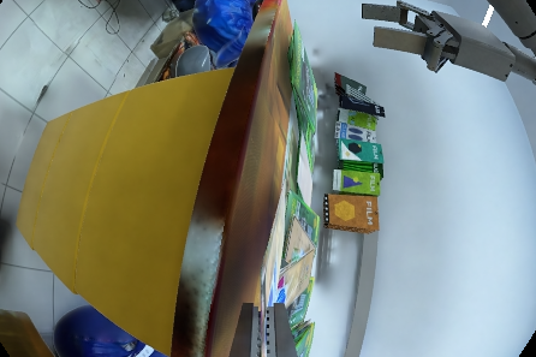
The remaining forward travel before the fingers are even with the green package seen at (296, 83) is 159 mm.
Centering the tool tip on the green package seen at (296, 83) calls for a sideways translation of 34 mm right.
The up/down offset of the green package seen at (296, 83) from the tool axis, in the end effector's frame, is 137 mm up.
